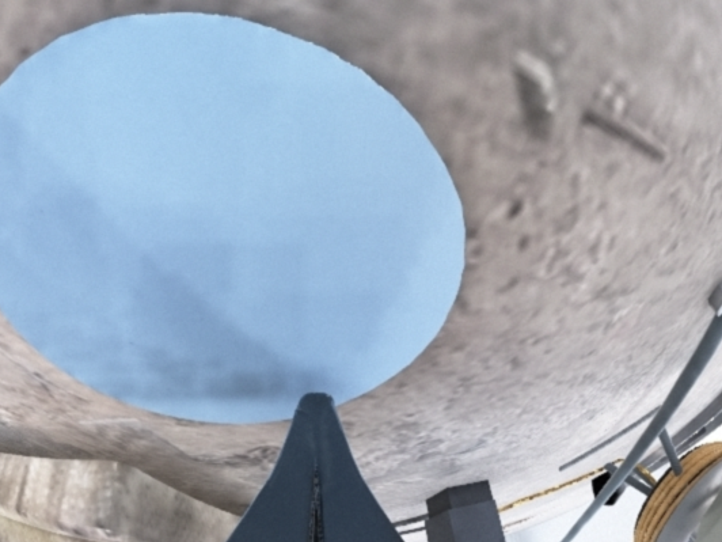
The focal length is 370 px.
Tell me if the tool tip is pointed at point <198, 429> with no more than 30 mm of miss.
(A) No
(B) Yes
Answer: A
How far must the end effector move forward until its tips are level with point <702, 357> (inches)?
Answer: 0.6 in
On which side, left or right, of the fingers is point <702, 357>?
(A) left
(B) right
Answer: B
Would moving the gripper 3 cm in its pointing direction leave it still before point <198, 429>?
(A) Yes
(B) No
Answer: B
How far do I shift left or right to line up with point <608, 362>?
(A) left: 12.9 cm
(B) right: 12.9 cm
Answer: B
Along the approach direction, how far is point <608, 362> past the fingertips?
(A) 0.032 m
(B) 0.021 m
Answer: B
